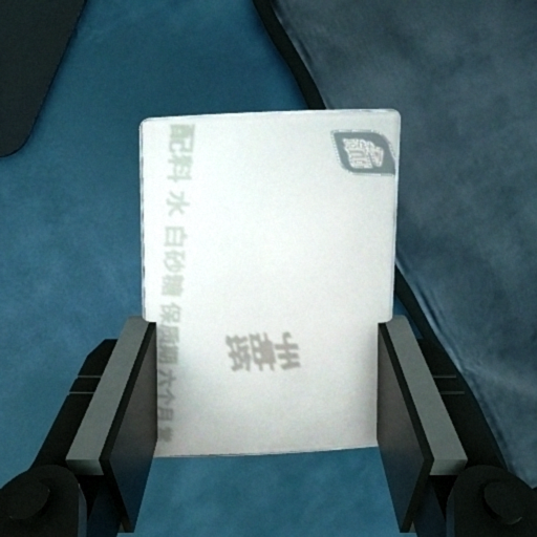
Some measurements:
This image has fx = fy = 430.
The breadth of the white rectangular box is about 2.1 inches.
